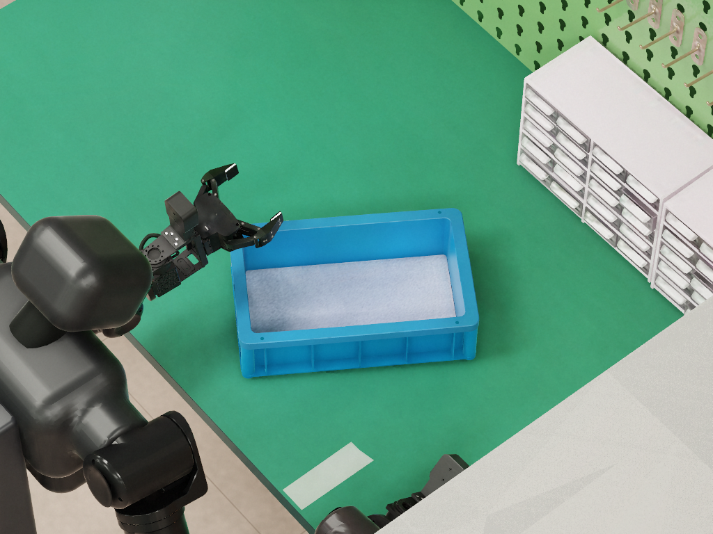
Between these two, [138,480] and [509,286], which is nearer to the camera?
[138,480]

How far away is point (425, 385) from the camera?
4329 mm

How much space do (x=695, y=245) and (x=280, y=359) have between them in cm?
68.2

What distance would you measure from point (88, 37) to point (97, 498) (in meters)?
1.35

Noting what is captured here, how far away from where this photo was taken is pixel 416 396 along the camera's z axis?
431.6 centimetres

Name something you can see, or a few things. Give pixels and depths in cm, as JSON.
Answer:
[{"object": "blue bin", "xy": [281, 353], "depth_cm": 431.7}]

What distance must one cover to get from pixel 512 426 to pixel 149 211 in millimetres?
730

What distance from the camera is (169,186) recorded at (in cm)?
456.8

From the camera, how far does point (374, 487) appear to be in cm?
421.2

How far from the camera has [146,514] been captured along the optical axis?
361.5 centimetres

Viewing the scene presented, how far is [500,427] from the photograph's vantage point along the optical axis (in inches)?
168.55

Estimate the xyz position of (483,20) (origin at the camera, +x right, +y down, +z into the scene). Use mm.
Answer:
(223, -433, 4769)

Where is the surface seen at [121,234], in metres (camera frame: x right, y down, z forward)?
(-0.318, -0.044, 3.677)

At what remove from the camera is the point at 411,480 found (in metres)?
4.22

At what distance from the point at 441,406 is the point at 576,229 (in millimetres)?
426

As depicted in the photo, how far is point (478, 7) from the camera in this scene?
187.37 inches

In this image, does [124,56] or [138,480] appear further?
[124,56]

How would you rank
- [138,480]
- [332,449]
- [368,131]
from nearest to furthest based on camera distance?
[138,480], [332,449], [368,131]
